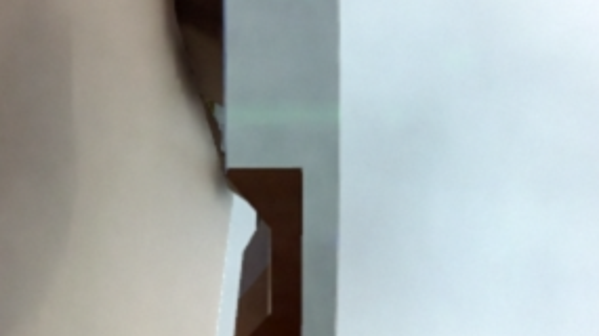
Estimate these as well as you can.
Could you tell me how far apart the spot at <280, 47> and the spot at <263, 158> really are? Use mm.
around 11 mm
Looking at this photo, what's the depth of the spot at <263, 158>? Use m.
around 0.068 m
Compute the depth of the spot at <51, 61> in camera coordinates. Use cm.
around 17.5 cm
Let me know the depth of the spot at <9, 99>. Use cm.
around 15.3 cm
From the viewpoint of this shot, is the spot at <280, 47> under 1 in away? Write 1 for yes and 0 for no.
0
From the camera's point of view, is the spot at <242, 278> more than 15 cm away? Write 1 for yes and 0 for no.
0
